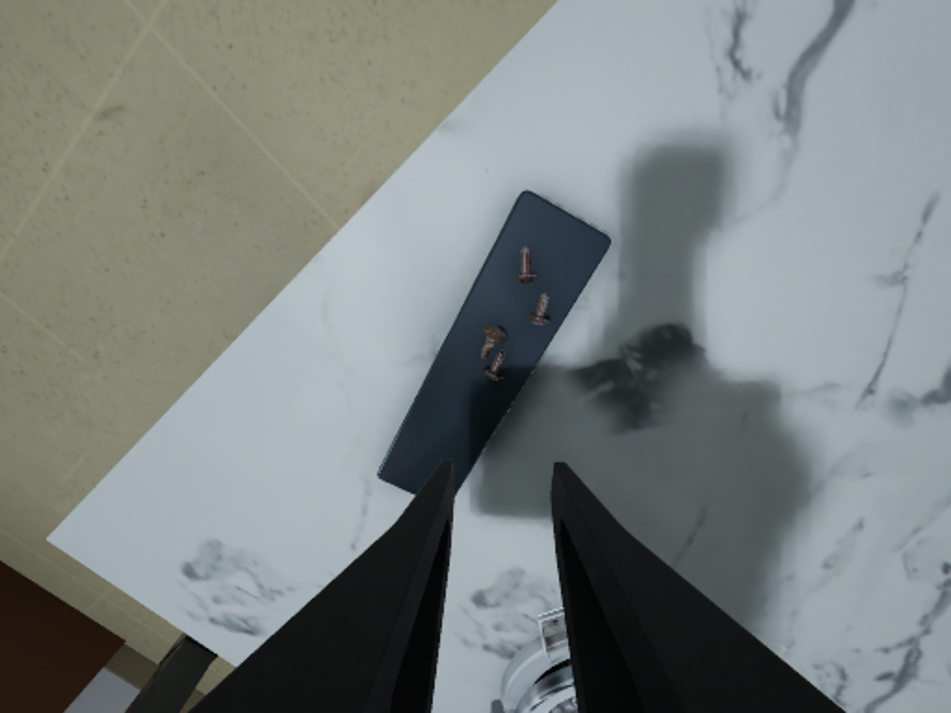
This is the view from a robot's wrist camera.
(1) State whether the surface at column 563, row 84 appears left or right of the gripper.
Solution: right
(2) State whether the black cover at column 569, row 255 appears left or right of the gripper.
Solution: right
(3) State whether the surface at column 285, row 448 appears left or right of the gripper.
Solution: left
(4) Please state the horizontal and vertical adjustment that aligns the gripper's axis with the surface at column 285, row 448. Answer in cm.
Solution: left 9.1; down 2.8
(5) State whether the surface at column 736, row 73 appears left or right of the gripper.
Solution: right
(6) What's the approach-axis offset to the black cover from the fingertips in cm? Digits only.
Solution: 4.1
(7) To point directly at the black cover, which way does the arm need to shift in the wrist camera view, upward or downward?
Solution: up
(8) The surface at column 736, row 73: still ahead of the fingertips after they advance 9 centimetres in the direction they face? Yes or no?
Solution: No
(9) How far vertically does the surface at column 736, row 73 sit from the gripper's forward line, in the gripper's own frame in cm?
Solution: up 10.3
